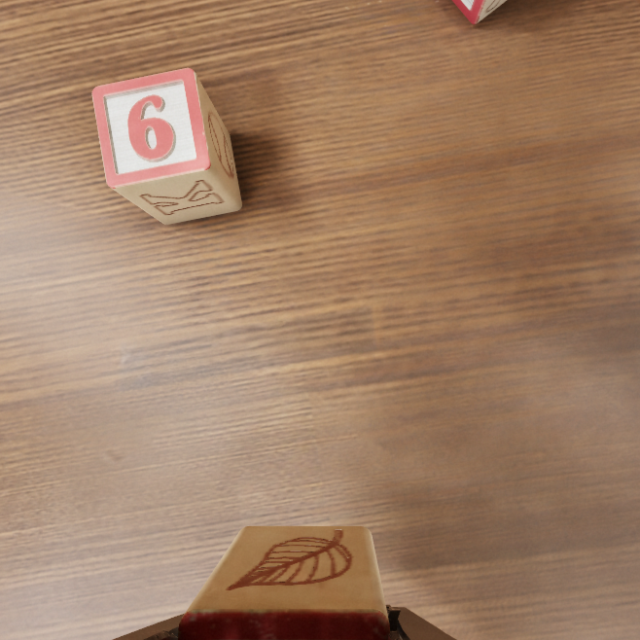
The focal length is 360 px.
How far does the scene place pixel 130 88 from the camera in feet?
0.354

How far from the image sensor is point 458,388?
0.400ft

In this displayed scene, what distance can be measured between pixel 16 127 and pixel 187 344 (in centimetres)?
10.3

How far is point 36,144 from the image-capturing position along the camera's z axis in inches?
5.61

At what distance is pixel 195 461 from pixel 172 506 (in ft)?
0.057

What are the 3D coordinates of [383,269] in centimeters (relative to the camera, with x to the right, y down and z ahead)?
(2.3, -1.7, 12.8)

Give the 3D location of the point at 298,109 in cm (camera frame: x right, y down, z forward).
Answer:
(-0.8, -7.5, 13.6)

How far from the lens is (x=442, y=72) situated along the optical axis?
0.434ft

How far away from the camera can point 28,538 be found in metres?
0.130

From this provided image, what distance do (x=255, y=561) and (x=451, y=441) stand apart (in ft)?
0.265

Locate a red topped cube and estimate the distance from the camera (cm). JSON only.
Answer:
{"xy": [145, 129], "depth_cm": 10.7}

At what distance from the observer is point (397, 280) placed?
0.417 ft

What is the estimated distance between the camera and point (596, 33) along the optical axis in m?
0.129

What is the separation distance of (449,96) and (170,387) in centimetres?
14.3

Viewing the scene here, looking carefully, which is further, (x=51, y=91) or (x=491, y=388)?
(x=51, y=91)

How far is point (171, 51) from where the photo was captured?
14.1 cm
